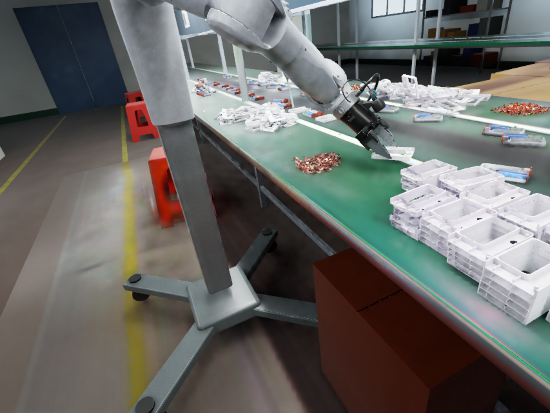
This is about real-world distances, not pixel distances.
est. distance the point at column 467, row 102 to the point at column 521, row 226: 1.01 m
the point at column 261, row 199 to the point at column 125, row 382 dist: 1.34 m
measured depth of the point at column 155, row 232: 2.18 m
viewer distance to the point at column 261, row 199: 2.25 m
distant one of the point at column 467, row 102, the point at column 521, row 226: The point at column 467, row 102
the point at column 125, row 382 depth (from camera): 1.21 m
